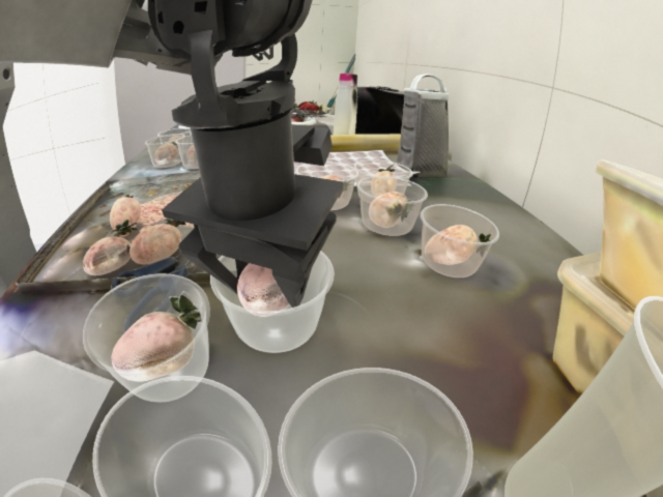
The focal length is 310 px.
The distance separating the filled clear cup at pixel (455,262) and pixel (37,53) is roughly 38 centimetres.
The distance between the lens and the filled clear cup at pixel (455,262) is 33 centimetres.
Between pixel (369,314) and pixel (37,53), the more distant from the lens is pixel (369,314).
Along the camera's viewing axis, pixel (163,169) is 64 centimetres out.
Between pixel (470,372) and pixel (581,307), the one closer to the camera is pixel (581,307).
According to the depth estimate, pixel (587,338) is 19 centimetres from the camera.
